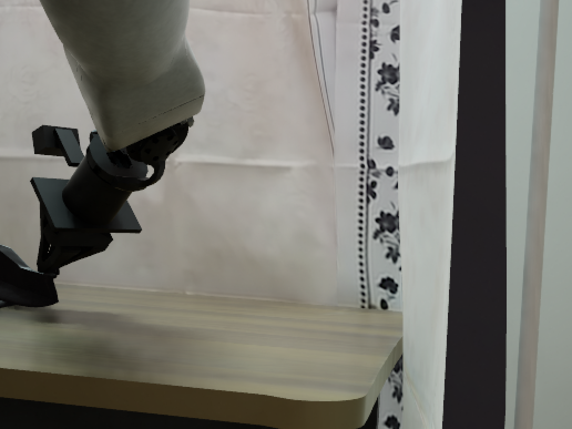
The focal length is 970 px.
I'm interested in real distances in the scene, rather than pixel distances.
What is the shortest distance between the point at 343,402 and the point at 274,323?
391 millimetres

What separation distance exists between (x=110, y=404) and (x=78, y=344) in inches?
5.93

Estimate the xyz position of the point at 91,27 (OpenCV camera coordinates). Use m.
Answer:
(-0.126, -0.121, 0.625)

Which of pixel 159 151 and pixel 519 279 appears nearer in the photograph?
pixel 159 151

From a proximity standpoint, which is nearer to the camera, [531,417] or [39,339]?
[39,339]

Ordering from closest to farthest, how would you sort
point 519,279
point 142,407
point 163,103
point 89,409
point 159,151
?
point 142,407
point 89,409
point 163,103
point 159,151
point 519,279

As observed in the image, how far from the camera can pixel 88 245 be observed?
96.0 cm

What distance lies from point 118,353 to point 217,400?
0.150 meters

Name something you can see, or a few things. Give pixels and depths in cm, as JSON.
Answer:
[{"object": "dark sock", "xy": [2, 269], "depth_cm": 102.8}]

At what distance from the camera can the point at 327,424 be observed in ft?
2.026

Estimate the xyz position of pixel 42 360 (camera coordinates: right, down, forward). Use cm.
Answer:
(-17.5, 10.5, 69.8)

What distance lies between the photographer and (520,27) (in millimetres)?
1822

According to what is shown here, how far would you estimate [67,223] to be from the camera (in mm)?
924

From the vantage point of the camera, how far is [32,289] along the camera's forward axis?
39.71 inches

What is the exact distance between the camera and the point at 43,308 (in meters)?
1.011

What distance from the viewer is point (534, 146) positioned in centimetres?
122.5

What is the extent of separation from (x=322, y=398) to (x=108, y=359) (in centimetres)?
18.3

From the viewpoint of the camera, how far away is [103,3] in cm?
60.0
